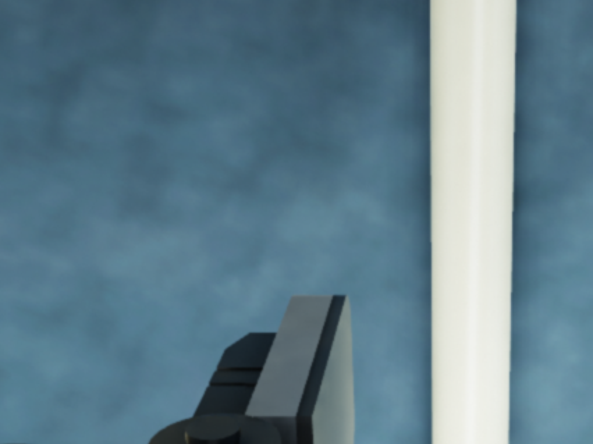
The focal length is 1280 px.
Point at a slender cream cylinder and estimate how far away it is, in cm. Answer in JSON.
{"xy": [480, 36], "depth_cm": 18.0}
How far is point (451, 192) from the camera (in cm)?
18.9
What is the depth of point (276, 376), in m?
0.132
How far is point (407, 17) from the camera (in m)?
0.192
